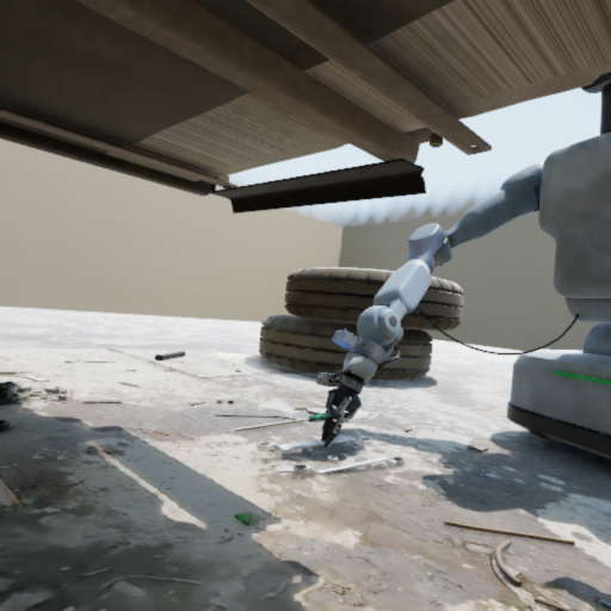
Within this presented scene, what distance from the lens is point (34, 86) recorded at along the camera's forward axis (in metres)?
0.65

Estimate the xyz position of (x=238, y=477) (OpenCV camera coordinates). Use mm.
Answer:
(-123, 314, 769)

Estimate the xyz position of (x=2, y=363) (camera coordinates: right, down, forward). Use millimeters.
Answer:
(-1163, 222, 1624)

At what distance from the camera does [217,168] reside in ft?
3.15

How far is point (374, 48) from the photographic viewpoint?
0.47 metres

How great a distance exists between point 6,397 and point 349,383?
34.73 inches

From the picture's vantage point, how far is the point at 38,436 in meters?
0.88

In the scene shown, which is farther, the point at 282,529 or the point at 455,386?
the point at 455,386

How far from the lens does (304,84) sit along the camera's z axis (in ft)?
1.77

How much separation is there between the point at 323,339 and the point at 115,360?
96.3 centimetres

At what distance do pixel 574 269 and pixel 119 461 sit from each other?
3.608ft

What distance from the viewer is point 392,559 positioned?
0.56m

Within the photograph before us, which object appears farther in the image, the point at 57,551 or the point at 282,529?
the point at 282,529

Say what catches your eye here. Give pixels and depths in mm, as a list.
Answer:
- silver ring wrench (399,462): 904 mm

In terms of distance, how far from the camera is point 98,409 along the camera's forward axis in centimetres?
111.9

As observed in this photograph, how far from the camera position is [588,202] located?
0.99m

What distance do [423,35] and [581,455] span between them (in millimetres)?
1143

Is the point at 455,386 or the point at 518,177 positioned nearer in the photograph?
the point at 518,177
